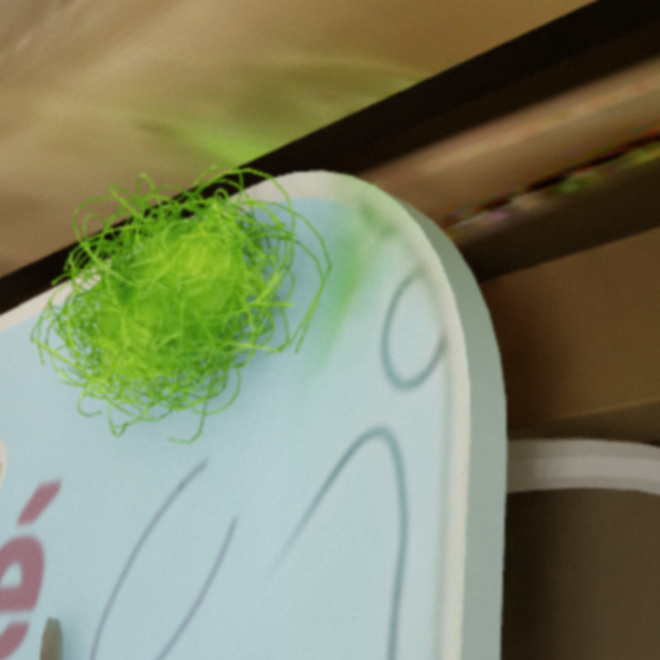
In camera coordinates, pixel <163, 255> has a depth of 26.9 centimeters.
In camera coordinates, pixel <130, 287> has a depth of 28.0 centimeters.
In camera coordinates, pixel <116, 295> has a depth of 28.1 centimeters.
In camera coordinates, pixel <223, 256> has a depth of 26.9 centimeters.
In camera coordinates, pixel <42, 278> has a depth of 48.7 centimeters.
